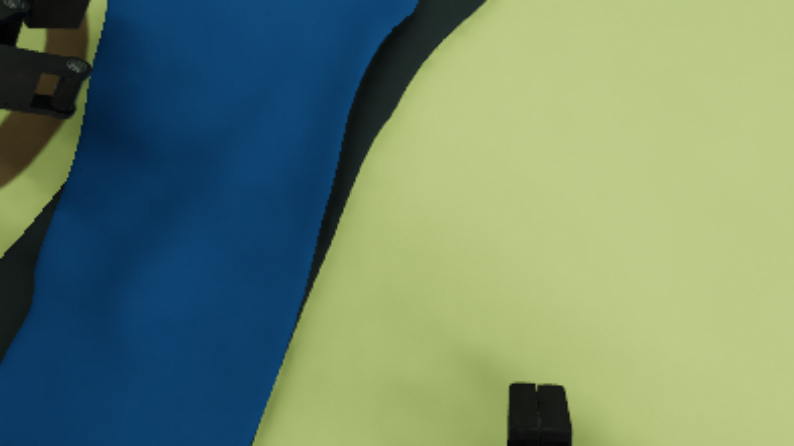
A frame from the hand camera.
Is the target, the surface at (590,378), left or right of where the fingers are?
Right

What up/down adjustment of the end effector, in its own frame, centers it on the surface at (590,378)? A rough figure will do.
Down 0.02 metres

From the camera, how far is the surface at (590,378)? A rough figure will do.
~0.22 metres

